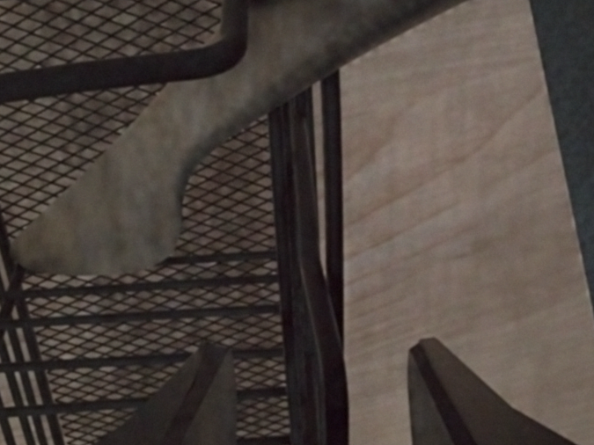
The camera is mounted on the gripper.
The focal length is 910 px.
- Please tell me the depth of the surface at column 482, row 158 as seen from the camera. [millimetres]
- around 257 millimeters
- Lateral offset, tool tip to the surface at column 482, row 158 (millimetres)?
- 52 millimeters right
